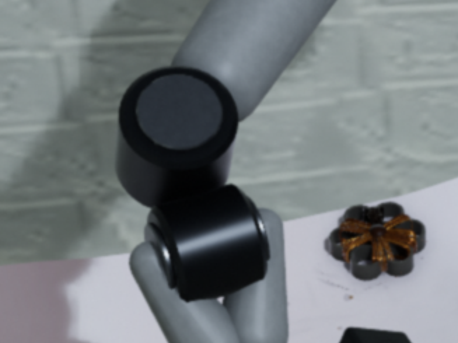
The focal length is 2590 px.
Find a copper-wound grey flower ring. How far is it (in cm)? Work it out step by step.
Location: (402, 241)
Edges: (329, 246), (425, 236)
Apparent size = √((425 - 329)² + (246 - 236)²) = 97 px
True size ≈ 6.5 cm
Distance from the camera = focal length · true size / apparent size = 2590 · 6.5 / 97 = 173.6 cm
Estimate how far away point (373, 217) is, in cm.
176.2
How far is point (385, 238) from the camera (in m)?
1.747
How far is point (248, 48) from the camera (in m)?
1.411
